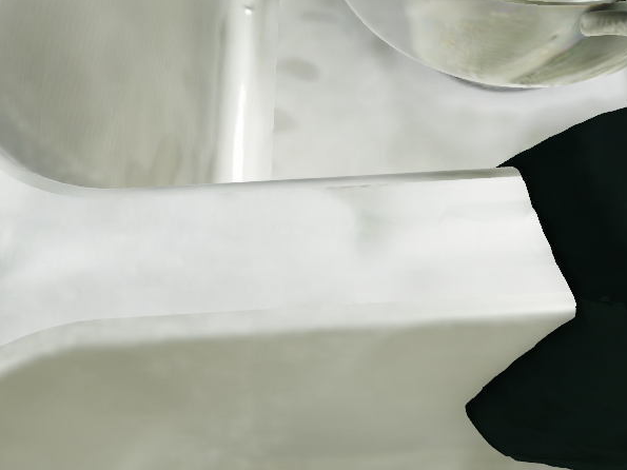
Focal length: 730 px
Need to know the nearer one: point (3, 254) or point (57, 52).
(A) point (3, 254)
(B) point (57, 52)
A

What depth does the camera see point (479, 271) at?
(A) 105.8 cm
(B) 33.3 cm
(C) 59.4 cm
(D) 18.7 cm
D

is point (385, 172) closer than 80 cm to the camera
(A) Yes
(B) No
A

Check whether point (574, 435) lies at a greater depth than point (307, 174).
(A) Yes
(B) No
B

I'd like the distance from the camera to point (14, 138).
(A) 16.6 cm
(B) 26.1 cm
B

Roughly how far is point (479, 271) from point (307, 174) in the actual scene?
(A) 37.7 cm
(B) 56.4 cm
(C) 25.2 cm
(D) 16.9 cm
C

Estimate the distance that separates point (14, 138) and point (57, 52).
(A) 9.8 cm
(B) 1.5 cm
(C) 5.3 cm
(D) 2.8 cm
C

